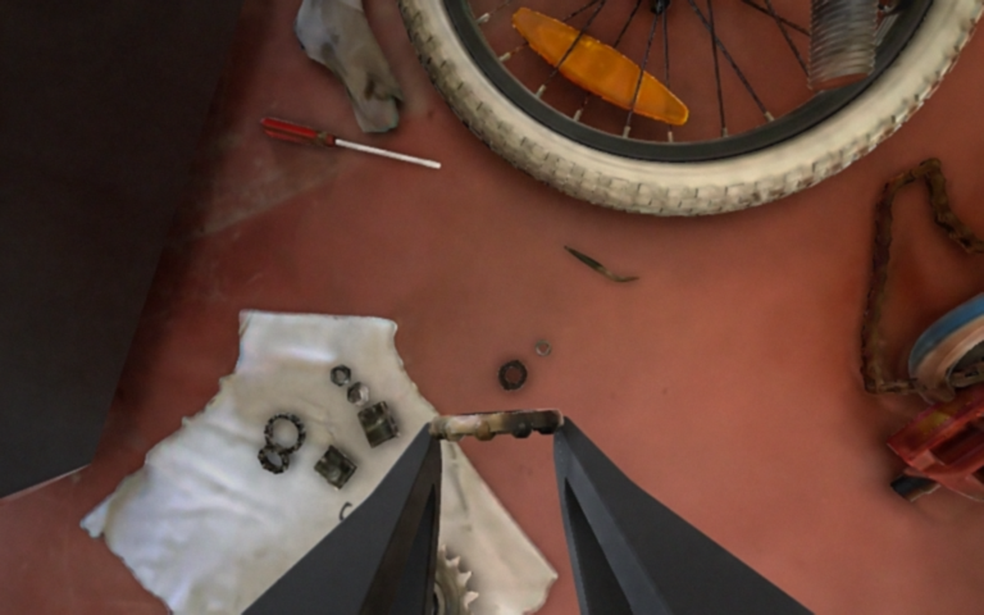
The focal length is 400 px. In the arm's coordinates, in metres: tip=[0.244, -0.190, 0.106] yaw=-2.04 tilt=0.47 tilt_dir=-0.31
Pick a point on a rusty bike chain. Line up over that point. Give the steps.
Rusty bike chain: at (884, 241)
Spot straight below the gripper: (510, 348)
Error right in the image ≈ 0.262 m
Error up in the image ≈ 0.067 m
Image right, in the arm's axes = (cos(yaw), sin(yaw)) = (cos(-2.04), sin(-2.04)) = (-0.452, -0.892)
Image up, in the arm's axes = (-sin(yaw), cos(yaw)) = (0.892, -0.452)
Move = error right × image right + error up × image up = 0.262 × (-0.452, -0.892) + 0.067 × (0.892, -0.452) = (-0.059, -0.264) m
Target = tip + move = (0.244, -0.190) + (-0.059, -0.264) = (0.185, -0.454) m
Distance to move = √((-0.059)² + (-0.264)²) = 0.271 m
Lined up before moving (within 0.02 m)? 0.271 ≥ 0.02, so no
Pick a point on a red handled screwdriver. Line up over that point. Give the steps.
Red handled screwdriver: at (281, 130)
Spot straight below the gripper: (510, 348)
Error right in the image ≈ -0.164 m
Error up in the image ≈ 0.170 m
Image right, in the arm's axes = (cos(yaw), sin(yaw)) = (cos(-2.04), sin(-2.04)) = (-0.452, -0.892)
Image up, in the arm's axes = (-sin(yaw), cos(yaw)) = (0.892, -0.452)
Move = error right × image right + error up × image up = -0.164 × (-0.452, -0.892) + 0.170 × (0.892, -0.452) = (0.226, 0.069) m
Target = tip + move = (0.244, -0.190) + (0.226, 0.069) = (0.470, -0.121) m
Distance to move = √(0.226² + 0.069²) = 0.236 m
Lined up before moving (within 0.02 m)? 0.236 ≥ 0.02, so no
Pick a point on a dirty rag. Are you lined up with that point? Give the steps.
Dirty rag: at (374, 91)
Spot straight below the gripper: (510, 348)
Error right in the image ≈ -0.088 m
Error up in the image ≈ 0.190 m
Image right, in the arm's axes = (cos(yaw), sin(yaw)) = (cos(-2.04), sin(-2.04)) = (-0.452, -0.892)
Image up, in the arm's axes = (-sin(yaw), cos(yaw)) = (0.892, -0.452)
Move = error right × image right + error up × image up = -0.088 × (-0.452, -0.892) + 0.190 × (0.892, -0.452) = (0.209, -0.007) m
Target = tip + move = (0.244, -0.190) + (0.209, -0.007) = (0.453, -0.197) m
Distance to move = √(0.209² + (-0.007)²) = 0.209 m
Lined up (within 0.02 m)? 0.209 ≥ 0.02, so no
